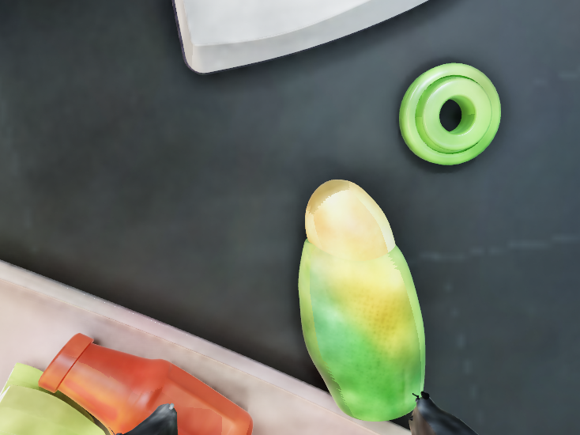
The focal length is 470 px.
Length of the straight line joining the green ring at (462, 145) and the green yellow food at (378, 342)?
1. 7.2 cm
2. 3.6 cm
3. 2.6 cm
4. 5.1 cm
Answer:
1
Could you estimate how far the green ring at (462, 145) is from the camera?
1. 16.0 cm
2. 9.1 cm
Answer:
1
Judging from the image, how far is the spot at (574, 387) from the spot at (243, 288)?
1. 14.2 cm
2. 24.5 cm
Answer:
1
